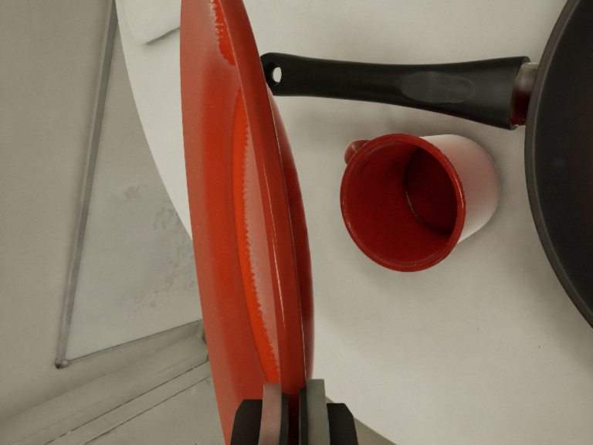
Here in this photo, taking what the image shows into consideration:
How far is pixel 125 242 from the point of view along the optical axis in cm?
122.5

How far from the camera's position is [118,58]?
0.95 m

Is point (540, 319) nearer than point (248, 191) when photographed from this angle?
No

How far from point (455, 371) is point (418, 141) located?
0.21 meters

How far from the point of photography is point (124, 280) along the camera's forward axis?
1.30 meters

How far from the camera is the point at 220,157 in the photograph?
1.069 feet

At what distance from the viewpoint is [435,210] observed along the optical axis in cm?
41.4

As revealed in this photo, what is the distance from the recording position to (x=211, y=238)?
13.71 inches

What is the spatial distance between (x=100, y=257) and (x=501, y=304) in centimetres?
100.7

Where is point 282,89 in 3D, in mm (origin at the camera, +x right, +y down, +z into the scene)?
(-10, -97, 381)

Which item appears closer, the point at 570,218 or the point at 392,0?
the point at 570,218

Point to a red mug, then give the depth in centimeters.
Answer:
[450, 185], 40.1 centimeters

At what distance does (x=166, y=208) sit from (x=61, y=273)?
27.2cm

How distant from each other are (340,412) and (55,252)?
113.7 cm

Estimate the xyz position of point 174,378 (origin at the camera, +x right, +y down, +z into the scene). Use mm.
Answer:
(-387, 495, 1673)

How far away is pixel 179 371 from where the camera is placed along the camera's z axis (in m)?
1.68

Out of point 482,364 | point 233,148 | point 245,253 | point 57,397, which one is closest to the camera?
point 245,253

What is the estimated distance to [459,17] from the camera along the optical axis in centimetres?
37.5
